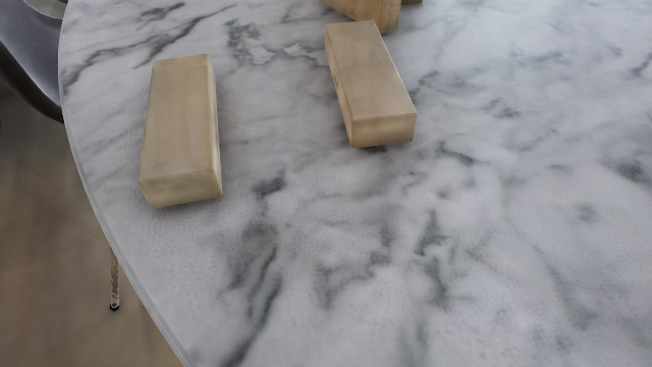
> Less than 0.3m from the camera: is that where the wooden block @ (186, 113) is?
yes
> If I'm looking through this camera, how far away is the surface at (385, 289)? No need to be exact.
0.12m
> How far does the surface at (243, 263) lie from the point of view of this shot? No need to be exact.
0.13m
> I'd like the distance from the camera to the surface at (265, 64). No need to be exact.
0.20m
